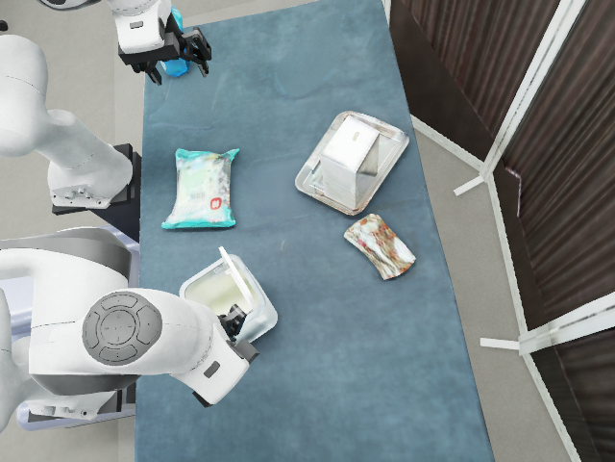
**Can you measure the white cardboard box at [345, 152] to the snack bag at [386, 258] (metres)? Just the number.**
0.25

**Is the spot at [106, 264] more remote from the camera than the white cardboard box at [345, 152]? True or false?**
False.

**How far is the spot at [462, 48] from the spot at [106, 151] (metres)? Just the number.**
1.08

**Between the spot at [174, 105] and the snack bag at [386, 258], which is further from where the shot was taken?**
spot at [174, 105]

